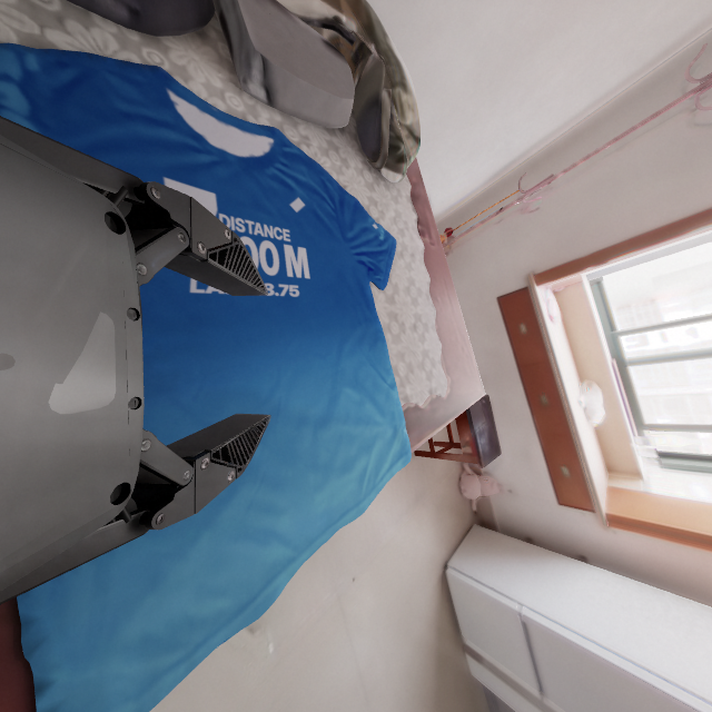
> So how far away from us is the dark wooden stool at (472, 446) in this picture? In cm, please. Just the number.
136.8
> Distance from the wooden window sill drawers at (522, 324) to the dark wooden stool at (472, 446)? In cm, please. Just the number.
85.3
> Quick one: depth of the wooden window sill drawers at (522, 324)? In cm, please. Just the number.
154.1
